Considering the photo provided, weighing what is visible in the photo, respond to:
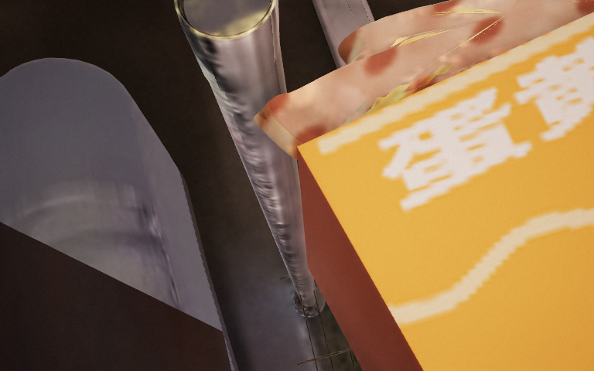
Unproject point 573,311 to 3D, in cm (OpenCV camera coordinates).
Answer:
(6.1, 2.8, 12.9)

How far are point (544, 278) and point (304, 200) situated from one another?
0.07 metres

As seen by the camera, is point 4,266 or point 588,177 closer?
point 4,266

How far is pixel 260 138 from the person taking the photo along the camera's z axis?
208 mm

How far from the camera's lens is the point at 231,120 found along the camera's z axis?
0.652 ft

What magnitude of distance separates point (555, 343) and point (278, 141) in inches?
3.47

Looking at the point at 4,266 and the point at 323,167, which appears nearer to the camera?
the point at 4,266

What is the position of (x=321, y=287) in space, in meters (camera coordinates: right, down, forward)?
(0.012, 0.049, 0.279)

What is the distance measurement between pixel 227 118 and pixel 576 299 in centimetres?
12.1

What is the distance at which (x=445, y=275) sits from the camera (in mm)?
133

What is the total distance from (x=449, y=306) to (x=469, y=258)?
0.040ft

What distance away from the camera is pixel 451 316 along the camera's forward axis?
0.13 m

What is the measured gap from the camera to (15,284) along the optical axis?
9.5 cm

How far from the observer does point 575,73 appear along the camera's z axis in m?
0.15

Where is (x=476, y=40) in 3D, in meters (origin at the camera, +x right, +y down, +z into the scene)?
(0.050, -0.040, 0.162)

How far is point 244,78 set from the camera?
0.17 m

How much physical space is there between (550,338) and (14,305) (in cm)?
10.7

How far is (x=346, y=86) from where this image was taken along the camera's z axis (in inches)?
6.33

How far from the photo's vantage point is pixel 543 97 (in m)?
0.15

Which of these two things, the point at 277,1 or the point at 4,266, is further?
the point at 277,1

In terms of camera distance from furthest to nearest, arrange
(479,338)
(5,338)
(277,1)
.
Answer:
(277,1) > (479,338) > (5,338)

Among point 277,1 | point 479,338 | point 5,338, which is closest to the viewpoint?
point 5,338

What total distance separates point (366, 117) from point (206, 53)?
46 millimetres
